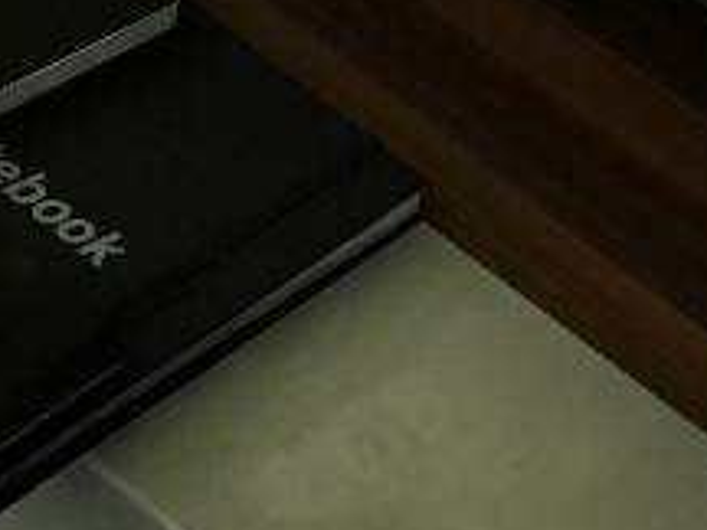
Q: Please tell me the depth of point (355, 220) as seen from the camera. In cm, please.
A: approximately 89.5cm
Q: What's the camera's distance to point (34, 24) in cm?
A: approximately 91.1cm
Q: How far is point (103, 328) from where the picture was taken in cm?
A: approximately 82.5cm
Q: What's the distance to point (492, 482) from the camera position in cm?
A: approximately 85.6cm
Q: If I'm looking through this camera, how far away is point (37, 211) in cm?
A: approximately 87.7cm
Q: Is point (132, 505) more than 200cm from where the picture was taken? Write 1 for yes and 0 for no.
A: 0
Q: Depth to point (296, 345), please. In cm, please.
A: approximately 88.1cm
Q: Can you measure point (37, 211) to point (296, 345) in cm?
A: approximately 8.2cm
